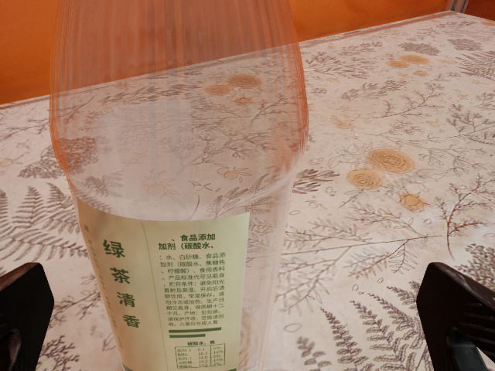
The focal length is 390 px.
The gripper needs to line up with point column 226, row 331; what side-to-side move does that take? Tell me briefly.
Roughly 4 mm left for point column 226, row 331.
The gripper needs to line up with point column 114, row 270; what side-to-side move does that take? Tell me briefly.
Roughly 33 mm left for point column 114, row 270.
The gripper needs to line up with point column 164, row 346; what side-to-side move does that take? Tell me briefly.
Roughly 24 mm left for point column 164, row 346.
Compute the distance along the gripper's forward axis from the finger tips to point column 164, row 346. Tell me briefly.
That'd be 11 mm.
depth of point column 226, row 331
Tell me briefly.
It's 123 mm away.
Tell me the distance from the camera to point column 114, row 270. Tell me briefly.
Roughly 104 mm.
